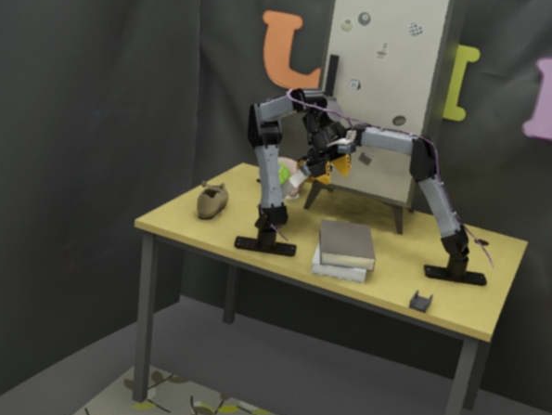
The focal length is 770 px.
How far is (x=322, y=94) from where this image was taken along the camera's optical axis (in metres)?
2.212

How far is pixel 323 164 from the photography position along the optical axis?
213.8 centimetres

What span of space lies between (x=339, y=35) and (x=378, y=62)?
163 mm

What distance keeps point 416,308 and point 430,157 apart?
0.502 metres

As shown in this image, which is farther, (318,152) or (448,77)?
(448,77)

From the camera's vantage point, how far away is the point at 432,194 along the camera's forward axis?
2407 mm

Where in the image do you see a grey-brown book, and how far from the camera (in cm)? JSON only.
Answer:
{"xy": [336, 238], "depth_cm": 244.9}

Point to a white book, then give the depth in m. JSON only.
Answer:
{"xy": [356, 278], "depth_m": 2.352}

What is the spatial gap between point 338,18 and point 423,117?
43.6 cm

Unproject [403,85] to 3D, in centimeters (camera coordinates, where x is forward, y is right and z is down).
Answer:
(255.5, 42.2, -40.4)

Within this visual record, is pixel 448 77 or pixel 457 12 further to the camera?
pixel 448 77

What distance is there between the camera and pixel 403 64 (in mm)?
2534

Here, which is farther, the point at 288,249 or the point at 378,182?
the point at 378,182

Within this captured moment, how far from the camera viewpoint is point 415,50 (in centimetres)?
250.6

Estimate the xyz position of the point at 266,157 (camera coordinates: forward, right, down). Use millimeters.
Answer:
(2391, -29, -155)

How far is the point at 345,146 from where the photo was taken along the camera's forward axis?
2.133m

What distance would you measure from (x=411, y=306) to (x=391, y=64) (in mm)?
826

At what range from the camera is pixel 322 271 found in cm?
236.6

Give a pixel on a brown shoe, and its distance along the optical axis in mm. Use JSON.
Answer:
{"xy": [208, 207], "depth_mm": 2611}

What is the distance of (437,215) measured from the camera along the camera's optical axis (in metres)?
2.419
